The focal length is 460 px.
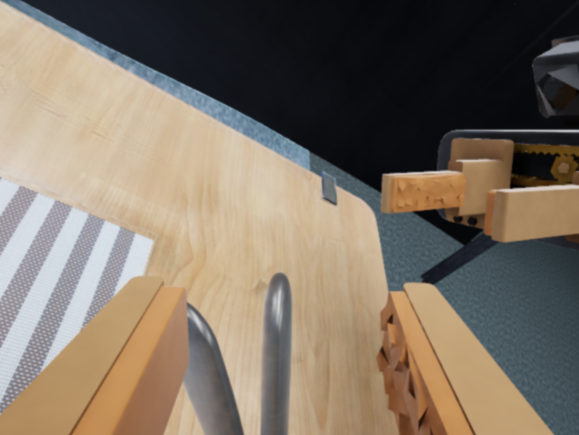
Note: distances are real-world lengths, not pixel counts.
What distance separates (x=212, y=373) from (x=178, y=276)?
0.256 m

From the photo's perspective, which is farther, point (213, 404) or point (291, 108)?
point (291, 108)

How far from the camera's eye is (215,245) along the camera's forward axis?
38.6 cm

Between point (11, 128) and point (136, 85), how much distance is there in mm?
136

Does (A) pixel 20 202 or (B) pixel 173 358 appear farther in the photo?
(A) pixel 20 202

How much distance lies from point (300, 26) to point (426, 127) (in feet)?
1.988

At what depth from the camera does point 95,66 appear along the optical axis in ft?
1.403

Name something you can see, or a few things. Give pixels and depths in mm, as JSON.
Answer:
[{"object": "silver knife", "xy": [278, 336], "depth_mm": 93}]

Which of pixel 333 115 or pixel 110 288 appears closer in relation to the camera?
pixel 110 288

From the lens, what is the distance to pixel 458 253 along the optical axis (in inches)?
64.32

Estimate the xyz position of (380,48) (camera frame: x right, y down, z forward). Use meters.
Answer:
(0.303, -0.562, 1.524)

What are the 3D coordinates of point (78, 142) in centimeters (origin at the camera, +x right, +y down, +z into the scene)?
(-16.4, -5.9, 36.5)

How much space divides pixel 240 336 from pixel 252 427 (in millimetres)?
64

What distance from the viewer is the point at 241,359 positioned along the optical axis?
0.337 metres

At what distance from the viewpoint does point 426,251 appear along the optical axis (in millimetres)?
1883

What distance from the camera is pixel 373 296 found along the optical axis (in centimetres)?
47.2

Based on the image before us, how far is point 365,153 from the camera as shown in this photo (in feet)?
5.974

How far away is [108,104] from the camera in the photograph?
409 mm
